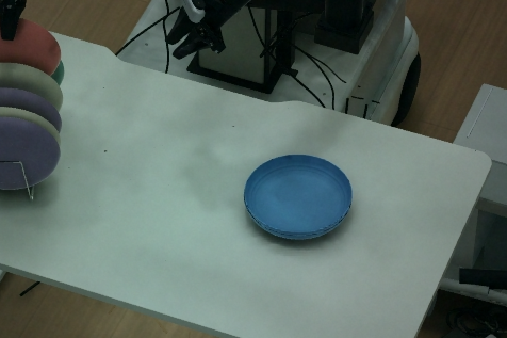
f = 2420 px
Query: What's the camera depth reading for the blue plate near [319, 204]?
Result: From the lens, the blue plate near [319, 204] is about 14.7ft away.
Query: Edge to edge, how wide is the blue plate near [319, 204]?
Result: Measured across, the blue plate near [319, 204] comes to 0.7ft.
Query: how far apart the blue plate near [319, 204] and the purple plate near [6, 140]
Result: The blue plate near [319, 204] and the purple plate near [6, 140] are 1.9ft apart.
